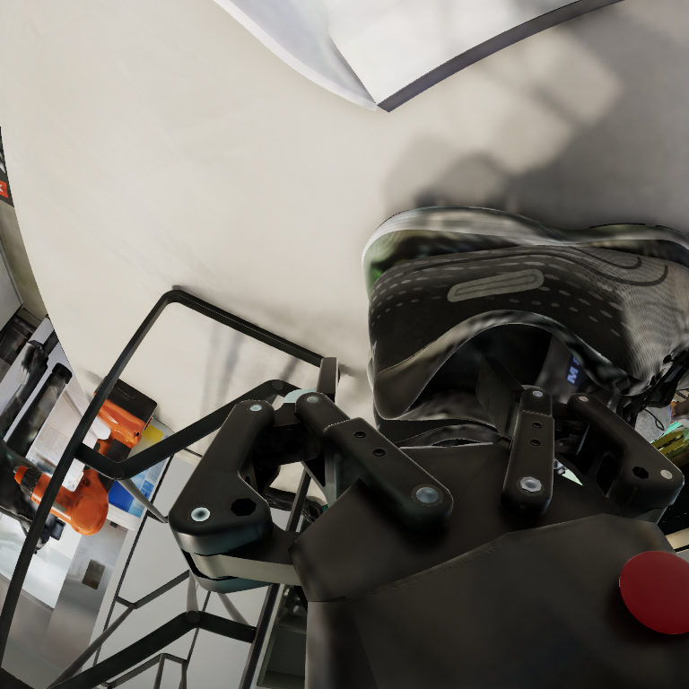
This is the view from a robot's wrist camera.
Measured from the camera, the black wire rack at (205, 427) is 257 millimetres away.
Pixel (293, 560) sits 66 millimetres from the camera.
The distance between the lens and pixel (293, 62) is 120 millimetres.
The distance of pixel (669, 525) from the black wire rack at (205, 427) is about 879 millimetres.
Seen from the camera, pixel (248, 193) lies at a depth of 213 millimetres.
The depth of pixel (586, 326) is 133 millimetres.
